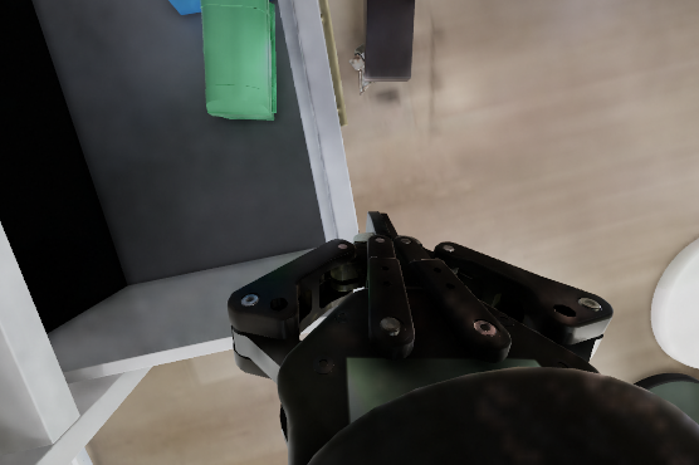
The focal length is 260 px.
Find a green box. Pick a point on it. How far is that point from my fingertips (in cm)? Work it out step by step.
Where the fingertips would meet: pixel (377, 226), depth ≈ 17.0 cm
Green box: pixel (235, 94), depth ≈ 30.8 cm
Forward = object depth − fingertip depth = 30.8 − 17.0 = 13.8 cm
Right of the fingertips ≈ -14.2 cm
Down from the fingertips ≈ -14.6 cm
Distance = √(forward² + right² + down²) = √(13.8² + (-14.2)² + (-14.6)²) = 24.6 cm
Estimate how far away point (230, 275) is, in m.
0.383
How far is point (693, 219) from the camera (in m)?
0.634
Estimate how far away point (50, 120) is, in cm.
35.5
